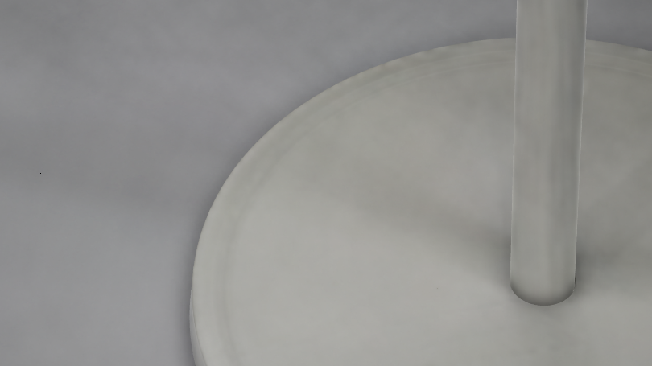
In this image, is pixel (65, 328) over 400 mm away from the camera? (yes/no)
yes
Measure pixel (631, 79) to pixel (569, 339), straight line. Use millimeters.
111 mm
Need depth of pixel (631, 79) from the camera. Use millimeters.
998 mm
depth from camera for pixel (484, 335)
Use millimeters.
925 mm
